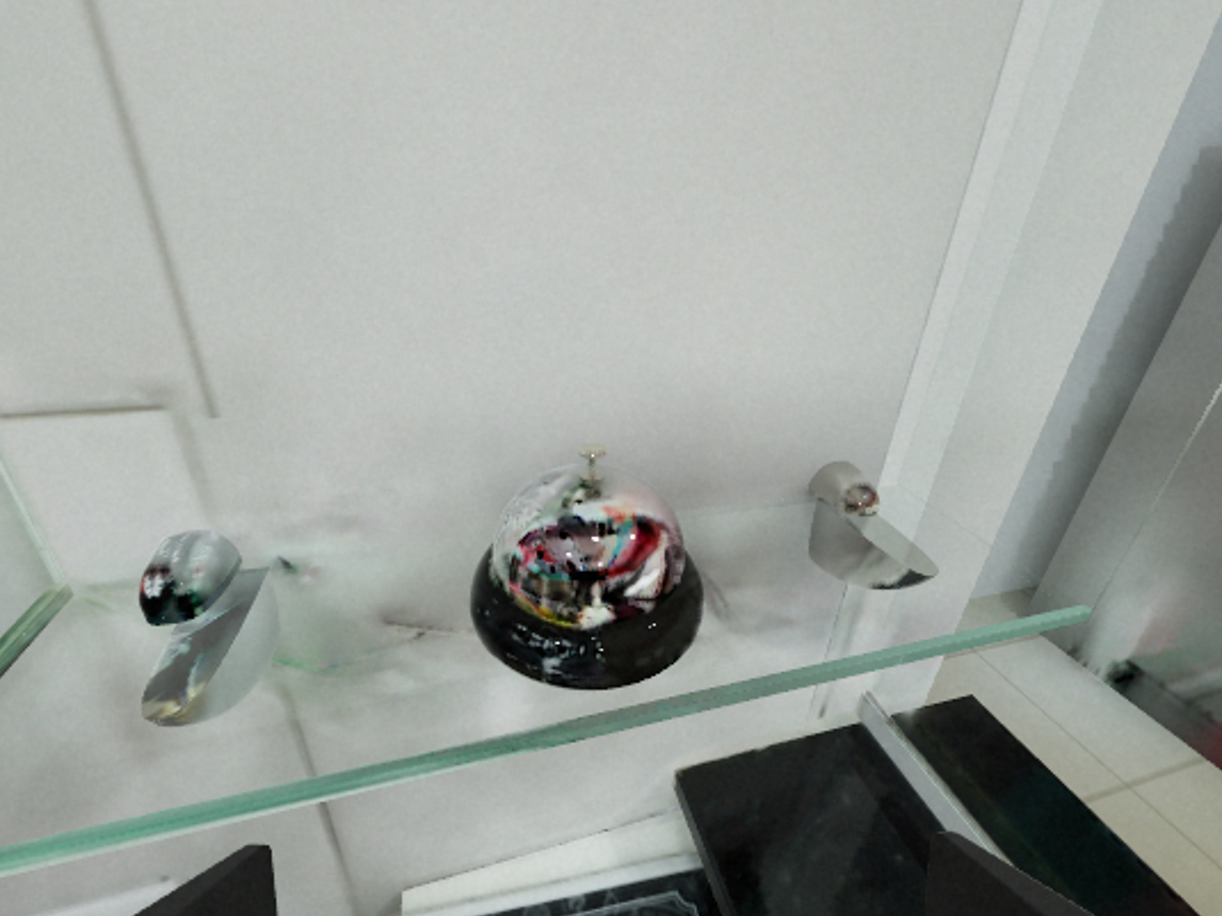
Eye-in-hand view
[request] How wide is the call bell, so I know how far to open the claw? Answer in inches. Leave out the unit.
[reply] 3.0
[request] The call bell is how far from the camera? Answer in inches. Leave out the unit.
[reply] 6.6
